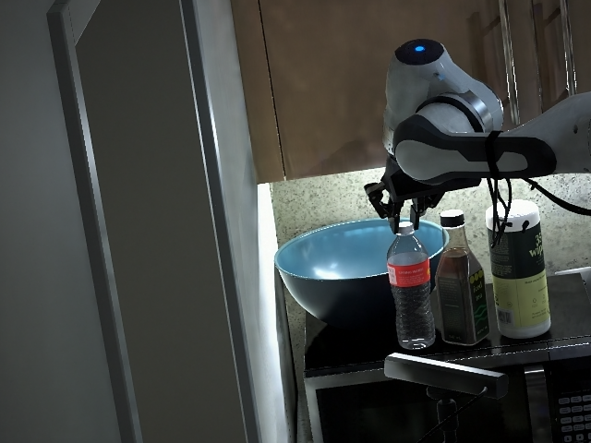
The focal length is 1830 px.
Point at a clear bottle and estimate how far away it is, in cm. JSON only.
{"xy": [412, 336], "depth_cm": 286.7}
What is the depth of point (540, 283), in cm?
289.6
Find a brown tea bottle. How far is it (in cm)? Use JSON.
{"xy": [456, 256], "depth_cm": 288.5}
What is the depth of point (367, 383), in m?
2.89
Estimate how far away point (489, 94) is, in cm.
258.7
